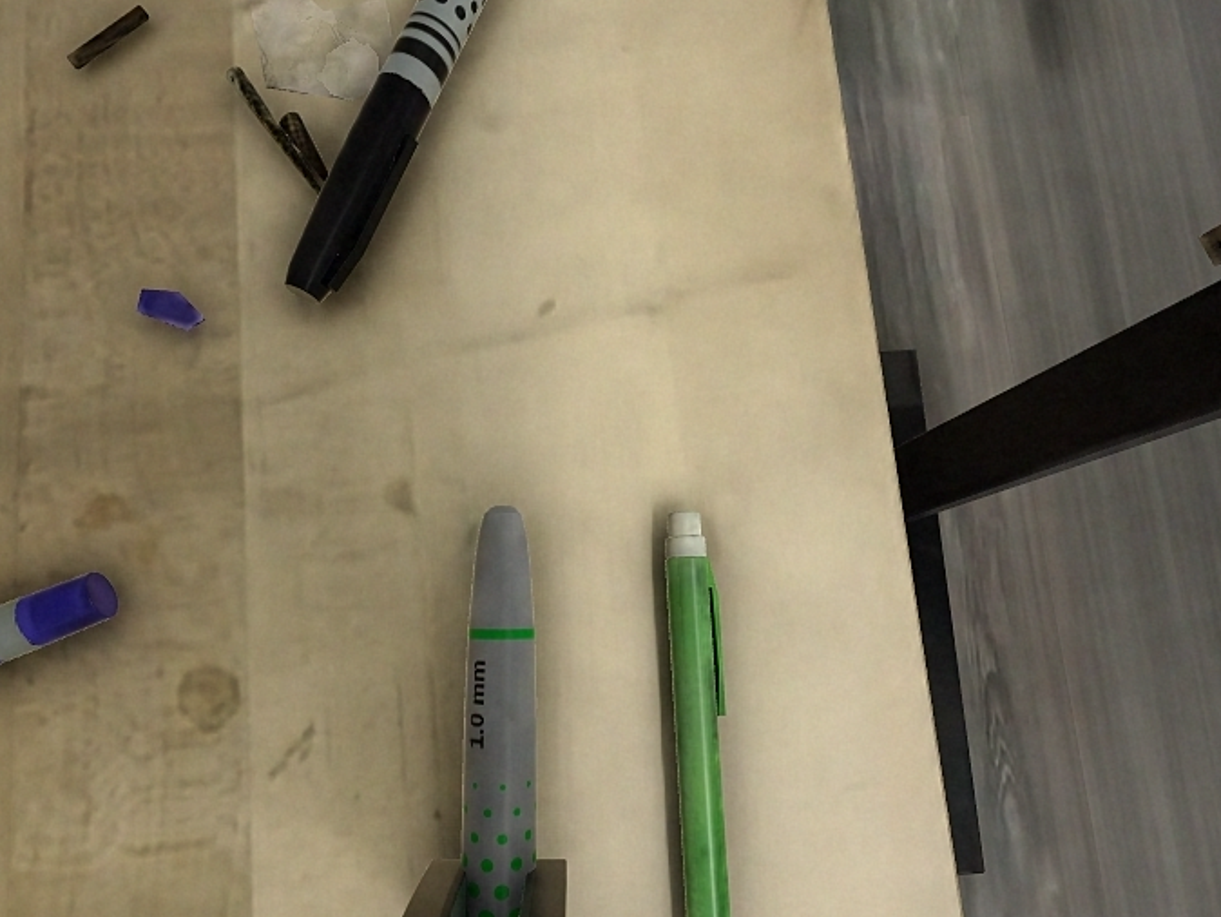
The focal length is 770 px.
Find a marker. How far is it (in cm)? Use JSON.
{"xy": [511, 629], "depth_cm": 12.9}
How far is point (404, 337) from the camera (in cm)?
16.6
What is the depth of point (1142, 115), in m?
1.20
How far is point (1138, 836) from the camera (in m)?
1.04
